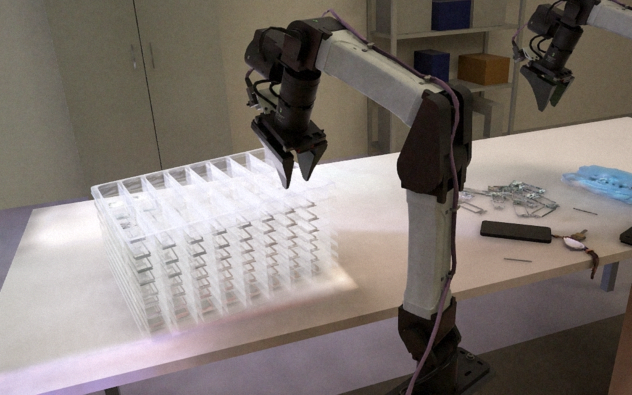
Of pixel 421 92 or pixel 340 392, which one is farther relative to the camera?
pixel 340 392

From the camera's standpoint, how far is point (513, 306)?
2294 millimetres

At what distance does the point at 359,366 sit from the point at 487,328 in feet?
1.868

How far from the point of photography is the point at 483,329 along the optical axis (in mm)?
2157

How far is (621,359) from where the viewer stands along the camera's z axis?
158.0 centimetres

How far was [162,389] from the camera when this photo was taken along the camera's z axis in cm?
192.7

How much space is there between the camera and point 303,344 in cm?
212.7

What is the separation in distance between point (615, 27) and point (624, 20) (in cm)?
2.4

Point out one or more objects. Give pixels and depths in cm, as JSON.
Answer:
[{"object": "clear plastic tray", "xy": [182, 208], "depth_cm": 110.2}, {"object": "blue plastic bag", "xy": [599, 180], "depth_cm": 152.7}, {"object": "full clear tray", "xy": [160, 250], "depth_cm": 93.4}]

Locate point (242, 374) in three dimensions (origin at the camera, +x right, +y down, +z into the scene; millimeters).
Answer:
(-271, 658, 1979)

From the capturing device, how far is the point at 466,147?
0.716 m

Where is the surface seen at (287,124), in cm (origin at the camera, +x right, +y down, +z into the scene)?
(-4.6, -11.6, 84.8)

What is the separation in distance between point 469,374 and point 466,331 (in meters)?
1.365

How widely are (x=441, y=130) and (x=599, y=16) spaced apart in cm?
83.4

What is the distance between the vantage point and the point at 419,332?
30.57 inches

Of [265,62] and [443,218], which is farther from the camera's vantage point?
[265,62]

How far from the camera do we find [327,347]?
2099 millimetres

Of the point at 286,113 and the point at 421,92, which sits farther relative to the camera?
the point at 286,113
